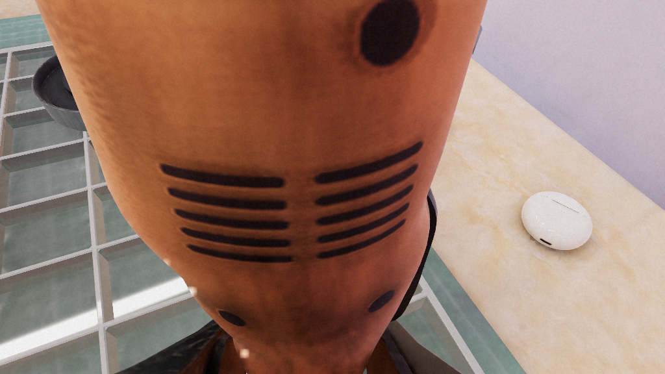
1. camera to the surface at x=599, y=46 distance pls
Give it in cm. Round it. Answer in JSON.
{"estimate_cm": 37}
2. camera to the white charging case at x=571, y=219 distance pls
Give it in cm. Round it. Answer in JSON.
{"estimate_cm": 29}
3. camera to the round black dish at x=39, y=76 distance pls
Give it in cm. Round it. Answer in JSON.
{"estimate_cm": 33}
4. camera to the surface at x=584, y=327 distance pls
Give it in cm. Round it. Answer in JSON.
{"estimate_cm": 26}
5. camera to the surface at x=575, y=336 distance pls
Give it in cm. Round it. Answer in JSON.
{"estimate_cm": 26}
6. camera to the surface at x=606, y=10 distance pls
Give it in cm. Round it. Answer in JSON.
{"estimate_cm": 35}
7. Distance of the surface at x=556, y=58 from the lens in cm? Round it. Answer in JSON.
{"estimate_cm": 41}
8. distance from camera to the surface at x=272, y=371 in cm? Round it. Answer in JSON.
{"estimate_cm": 9}
